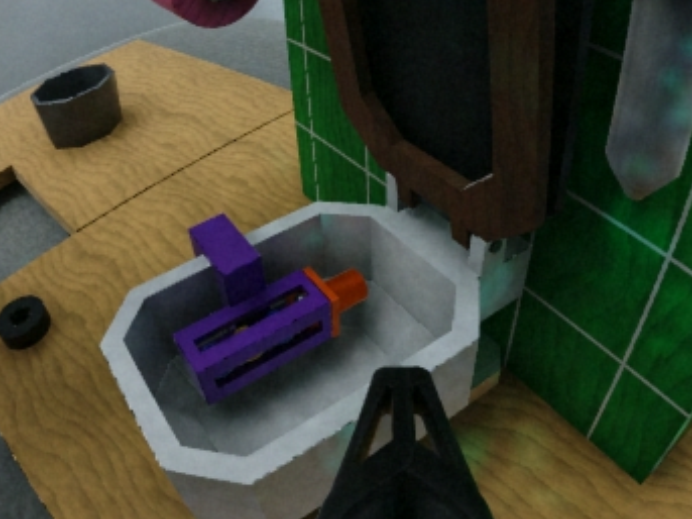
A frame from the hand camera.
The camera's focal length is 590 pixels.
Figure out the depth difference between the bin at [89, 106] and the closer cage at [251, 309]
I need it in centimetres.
16.1
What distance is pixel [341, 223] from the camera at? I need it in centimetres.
17.5
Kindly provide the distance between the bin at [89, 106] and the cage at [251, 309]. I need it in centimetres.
23.1
